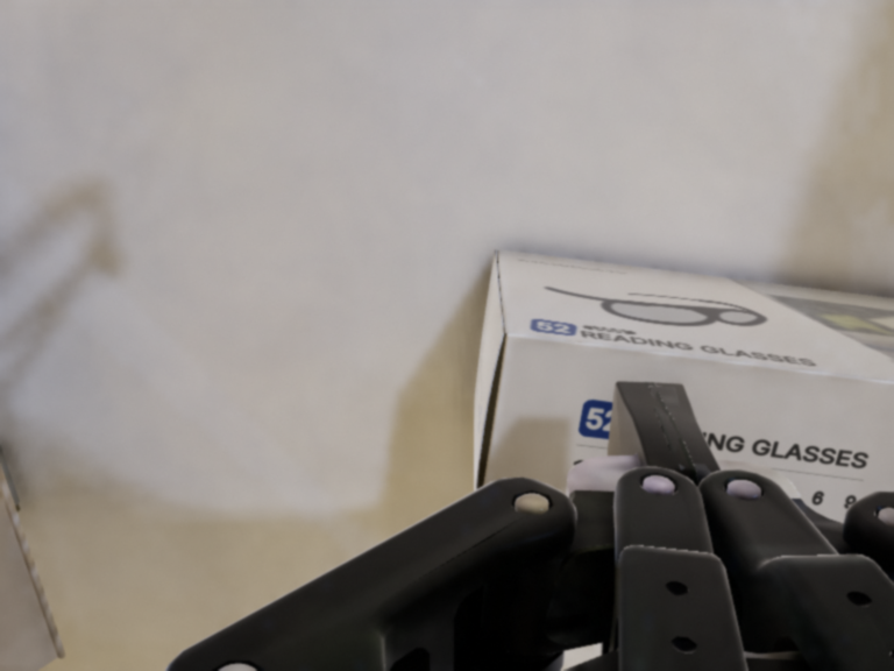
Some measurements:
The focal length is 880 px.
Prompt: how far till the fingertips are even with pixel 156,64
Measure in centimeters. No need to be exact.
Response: 12 centimeters

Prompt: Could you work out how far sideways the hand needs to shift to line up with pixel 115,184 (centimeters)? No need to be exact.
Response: Left by 15 centimeters

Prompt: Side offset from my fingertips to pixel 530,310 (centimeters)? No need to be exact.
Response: Left by 2 centimeters

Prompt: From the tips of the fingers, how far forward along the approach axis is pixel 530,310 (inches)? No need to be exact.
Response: 2 inches

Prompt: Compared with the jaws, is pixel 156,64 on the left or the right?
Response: Left

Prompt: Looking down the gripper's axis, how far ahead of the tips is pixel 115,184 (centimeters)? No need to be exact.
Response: 12 centimeters

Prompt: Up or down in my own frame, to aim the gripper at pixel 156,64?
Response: Up

